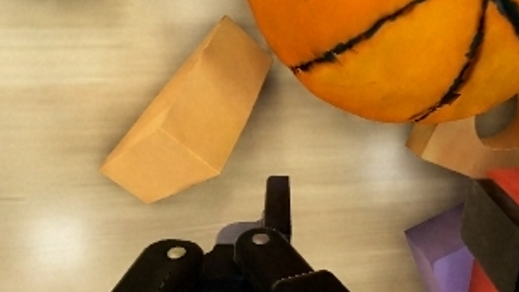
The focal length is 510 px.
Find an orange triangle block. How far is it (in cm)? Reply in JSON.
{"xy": [147, 159], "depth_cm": 23.9}
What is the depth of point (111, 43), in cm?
25.1
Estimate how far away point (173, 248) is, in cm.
11.3
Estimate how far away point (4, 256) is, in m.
0.281
